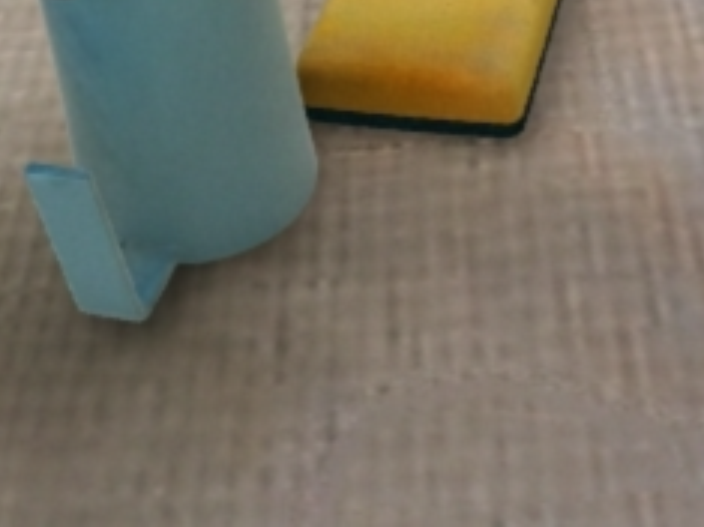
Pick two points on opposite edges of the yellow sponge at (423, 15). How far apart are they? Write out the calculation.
True size ≈ 7.6 cm
Edges: (324, 8), (553, 25)
Size in pixels = sqrt((553 - 324)^2 + (25 - 8)^2) = 230 px
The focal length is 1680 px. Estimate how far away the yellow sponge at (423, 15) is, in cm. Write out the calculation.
Depth = focal length * true size / size in pixels = 1680 * 7.6 / 230 = 55.5 cm
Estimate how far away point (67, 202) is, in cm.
44.3
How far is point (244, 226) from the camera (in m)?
0.498
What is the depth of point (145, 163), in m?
0.483
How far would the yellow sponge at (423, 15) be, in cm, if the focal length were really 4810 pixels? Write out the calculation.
Depth = focal length * true size / size in pixels = 4810 * 7.6 / 230 = 158.9 cm
